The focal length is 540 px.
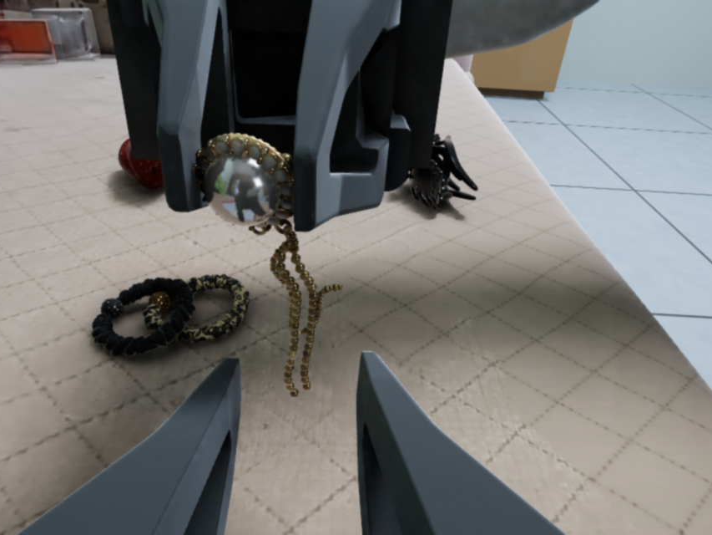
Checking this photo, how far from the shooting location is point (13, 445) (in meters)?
0.230

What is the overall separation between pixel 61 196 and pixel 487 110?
21.34 inches

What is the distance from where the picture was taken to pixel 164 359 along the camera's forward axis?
286mm

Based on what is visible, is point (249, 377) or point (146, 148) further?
point (249, 377)

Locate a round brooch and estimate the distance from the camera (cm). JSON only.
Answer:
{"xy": [247, 176], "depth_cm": 8.5}

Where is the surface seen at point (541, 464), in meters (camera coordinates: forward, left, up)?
(0.242, -0.082, -0.088)

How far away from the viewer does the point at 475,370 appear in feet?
0.959

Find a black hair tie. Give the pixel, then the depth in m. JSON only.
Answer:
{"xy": [164, 285], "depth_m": 0.316}

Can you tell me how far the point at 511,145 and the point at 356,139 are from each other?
0.525 meters

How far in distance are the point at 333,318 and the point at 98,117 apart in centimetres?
42.5

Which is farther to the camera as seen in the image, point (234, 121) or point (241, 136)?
point (234, 121)

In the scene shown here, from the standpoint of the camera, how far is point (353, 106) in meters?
0.138

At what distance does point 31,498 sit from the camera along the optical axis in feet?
0.690

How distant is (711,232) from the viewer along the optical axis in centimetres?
136.0

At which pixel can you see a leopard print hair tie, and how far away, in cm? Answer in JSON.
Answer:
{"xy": [235, 319], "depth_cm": 31.1}

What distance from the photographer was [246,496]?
0.221 meters

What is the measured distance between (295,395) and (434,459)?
56 mm

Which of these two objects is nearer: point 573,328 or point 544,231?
point 573,328

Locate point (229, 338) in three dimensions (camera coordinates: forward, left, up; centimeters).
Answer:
(30.5, 7.2, -4.1)

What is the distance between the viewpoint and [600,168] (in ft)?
5.550

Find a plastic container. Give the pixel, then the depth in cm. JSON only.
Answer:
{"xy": [36, 40], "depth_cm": 76.0}
